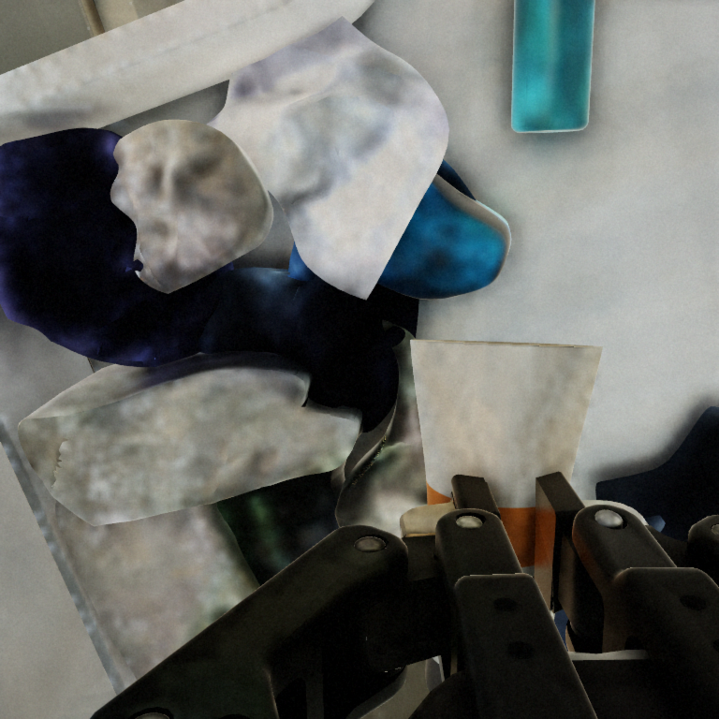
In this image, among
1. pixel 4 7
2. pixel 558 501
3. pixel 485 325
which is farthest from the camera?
pixel 4 7

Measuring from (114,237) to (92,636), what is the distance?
0.498 ft

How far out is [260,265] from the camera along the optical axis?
0.961 ft

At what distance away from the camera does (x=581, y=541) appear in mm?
120

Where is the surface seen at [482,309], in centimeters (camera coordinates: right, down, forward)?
(5.0, -2.0, 28.7)

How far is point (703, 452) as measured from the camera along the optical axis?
0.903ft

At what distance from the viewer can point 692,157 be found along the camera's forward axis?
263mm

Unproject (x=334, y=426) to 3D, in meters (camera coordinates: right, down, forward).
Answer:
(-0.009, 0.024, 0.257)

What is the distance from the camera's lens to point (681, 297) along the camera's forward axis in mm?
277

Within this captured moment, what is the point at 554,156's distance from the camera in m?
0.268

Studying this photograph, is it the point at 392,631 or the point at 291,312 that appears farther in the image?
the point at 291,312

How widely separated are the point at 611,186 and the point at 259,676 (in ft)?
0.774

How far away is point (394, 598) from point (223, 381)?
0.134m

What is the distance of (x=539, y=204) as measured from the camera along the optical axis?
0.274 meters

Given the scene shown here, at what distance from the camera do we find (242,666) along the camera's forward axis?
0.294 ft

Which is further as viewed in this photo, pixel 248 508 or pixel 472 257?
pixel 248 508

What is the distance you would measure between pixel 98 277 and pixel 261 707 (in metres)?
0.206
